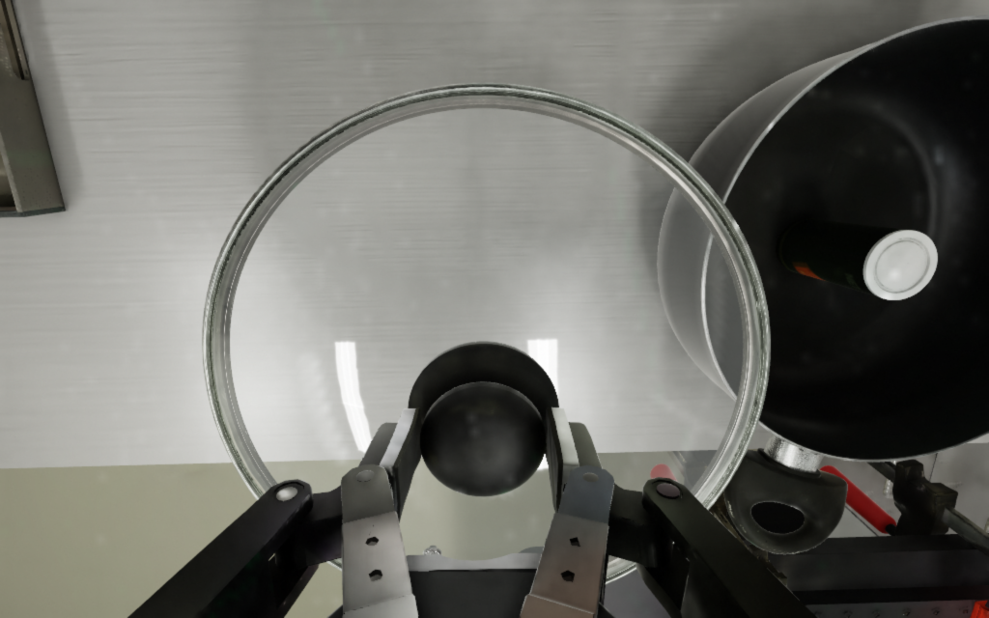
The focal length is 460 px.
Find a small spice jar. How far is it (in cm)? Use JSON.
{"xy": [819, 258], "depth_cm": 29.8}
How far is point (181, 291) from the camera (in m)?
0.35
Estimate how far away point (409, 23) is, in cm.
30.6
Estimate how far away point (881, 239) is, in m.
0.26
